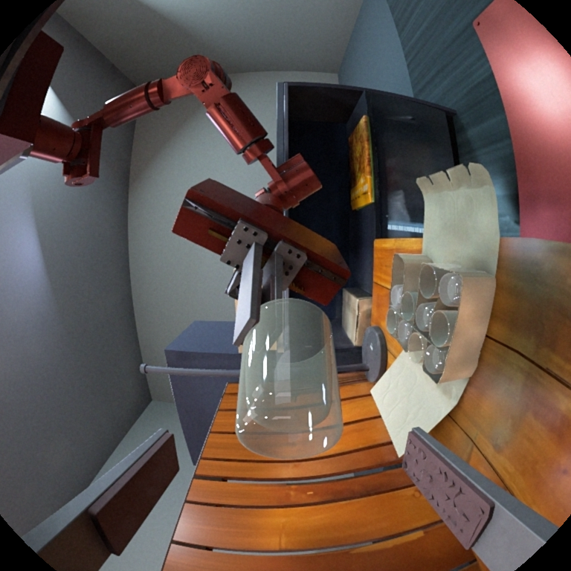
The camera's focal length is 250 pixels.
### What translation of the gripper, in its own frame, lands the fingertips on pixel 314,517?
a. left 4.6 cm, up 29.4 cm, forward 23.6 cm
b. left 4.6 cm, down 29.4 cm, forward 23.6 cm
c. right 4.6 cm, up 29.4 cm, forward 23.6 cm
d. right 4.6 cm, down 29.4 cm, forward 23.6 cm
d. right 4.6 cm, down 29.4 cm, forward 23.6 cm

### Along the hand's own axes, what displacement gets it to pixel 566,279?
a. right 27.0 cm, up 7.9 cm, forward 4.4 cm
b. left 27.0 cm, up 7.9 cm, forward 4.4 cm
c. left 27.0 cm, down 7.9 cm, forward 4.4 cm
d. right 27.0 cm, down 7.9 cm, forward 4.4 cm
a. right 27.0 cm, up 7.9 cm, forward 4.4 cm

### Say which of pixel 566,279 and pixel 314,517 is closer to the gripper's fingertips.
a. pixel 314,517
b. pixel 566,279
b. pixel 566,279

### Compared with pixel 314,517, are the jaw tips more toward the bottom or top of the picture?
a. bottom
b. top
b. top

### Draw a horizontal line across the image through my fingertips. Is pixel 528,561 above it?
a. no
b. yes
a. no

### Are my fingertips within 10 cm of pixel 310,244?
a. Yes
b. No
b. No

